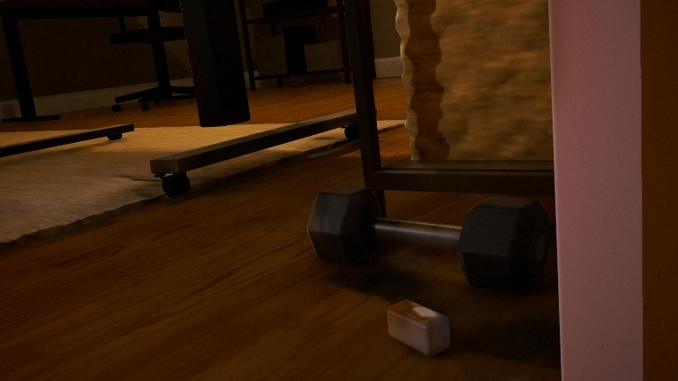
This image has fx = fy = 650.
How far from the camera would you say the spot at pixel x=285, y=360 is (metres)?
0.502 m.
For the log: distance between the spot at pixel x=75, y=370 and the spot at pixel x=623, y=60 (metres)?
It comes to 0.485 m.
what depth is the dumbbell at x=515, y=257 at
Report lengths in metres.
Looks like 0.555 m.
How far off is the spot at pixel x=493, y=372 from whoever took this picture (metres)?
Depth: 0.451 m.
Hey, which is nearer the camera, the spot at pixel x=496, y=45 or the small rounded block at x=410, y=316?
The nearer one is the small rounded block at x=410, y=316.
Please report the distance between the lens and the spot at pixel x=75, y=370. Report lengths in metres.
Depth: 0.523 m.
